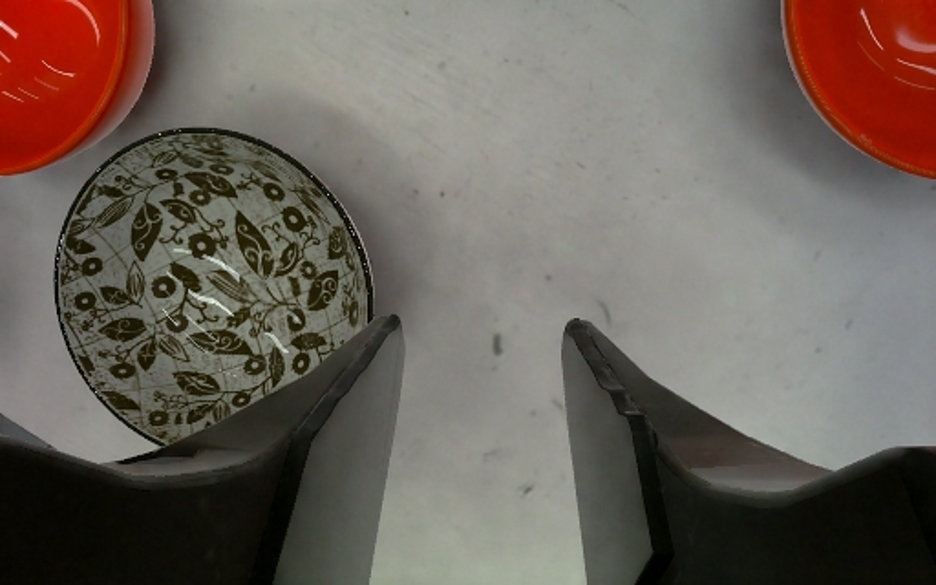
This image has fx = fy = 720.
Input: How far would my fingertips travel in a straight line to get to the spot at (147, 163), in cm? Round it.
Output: 17
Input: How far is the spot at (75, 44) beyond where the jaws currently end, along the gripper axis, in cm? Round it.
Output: 16
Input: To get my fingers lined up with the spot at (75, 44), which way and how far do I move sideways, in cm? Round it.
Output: left 17
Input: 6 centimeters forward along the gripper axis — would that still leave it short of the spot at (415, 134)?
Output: yes
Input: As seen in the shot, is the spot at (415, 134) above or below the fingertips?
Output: above
